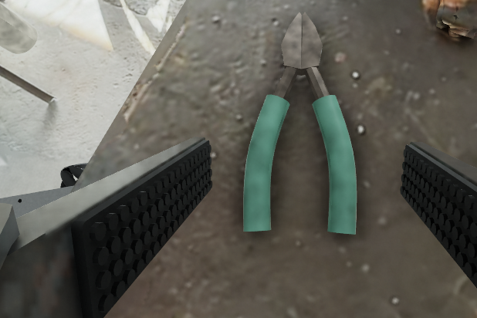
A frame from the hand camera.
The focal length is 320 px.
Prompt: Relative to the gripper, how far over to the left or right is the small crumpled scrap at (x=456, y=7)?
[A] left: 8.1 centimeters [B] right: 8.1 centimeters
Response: [B]

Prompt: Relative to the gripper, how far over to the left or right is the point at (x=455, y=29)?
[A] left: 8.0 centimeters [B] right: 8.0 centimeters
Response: [B]

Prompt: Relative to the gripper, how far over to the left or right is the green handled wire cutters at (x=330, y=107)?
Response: Right: 1.2 centimeters.

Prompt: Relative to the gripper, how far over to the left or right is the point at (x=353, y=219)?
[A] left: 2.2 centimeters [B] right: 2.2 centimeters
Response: [B]

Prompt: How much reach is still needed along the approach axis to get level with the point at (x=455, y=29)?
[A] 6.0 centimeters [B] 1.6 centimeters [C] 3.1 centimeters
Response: [A]

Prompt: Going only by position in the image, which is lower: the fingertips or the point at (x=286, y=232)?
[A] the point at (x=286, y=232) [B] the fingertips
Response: [A]

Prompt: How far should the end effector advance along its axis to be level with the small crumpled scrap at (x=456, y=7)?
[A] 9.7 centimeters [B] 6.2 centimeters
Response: [B]

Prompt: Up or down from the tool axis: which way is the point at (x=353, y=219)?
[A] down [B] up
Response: [A]

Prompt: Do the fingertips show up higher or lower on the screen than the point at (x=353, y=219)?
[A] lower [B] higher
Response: [B]

